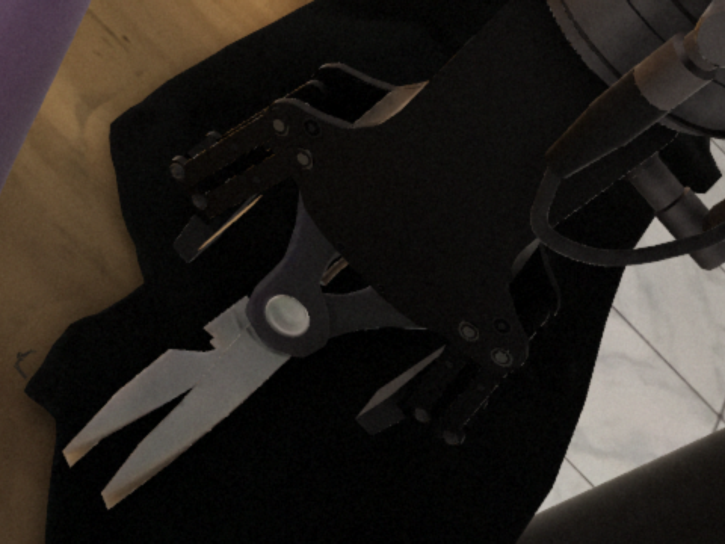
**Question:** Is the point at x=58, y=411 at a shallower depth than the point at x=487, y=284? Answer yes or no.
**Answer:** no

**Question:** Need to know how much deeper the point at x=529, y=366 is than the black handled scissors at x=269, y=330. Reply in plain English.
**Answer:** Along the optical axis, the point at x=529, y=366 is offset behind the black handled scissors at x=269, y=330 by 94 mm.

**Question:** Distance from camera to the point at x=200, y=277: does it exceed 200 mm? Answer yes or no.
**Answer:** yes

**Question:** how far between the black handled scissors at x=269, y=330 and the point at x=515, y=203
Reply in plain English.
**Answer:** The distance separating the black handled scissors at x=269, y=330 and the point at x=515, y=203 is roughly 132 mm.

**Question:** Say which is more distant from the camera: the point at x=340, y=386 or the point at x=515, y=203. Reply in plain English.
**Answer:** Seen from the camera, of the point at x=340, y=386 and the point at x=515, y=203 the further one is the point at x=340, y=386.

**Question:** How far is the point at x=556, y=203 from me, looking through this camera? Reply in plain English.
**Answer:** The point at x=556, y=203 appears at a camera distance of 214 mm.

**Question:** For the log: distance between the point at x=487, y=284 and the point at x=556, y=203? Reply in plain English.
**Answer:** The actual distance between the point at x=487, y=284 and the point at x=556, y=203 is close to 31 mm.

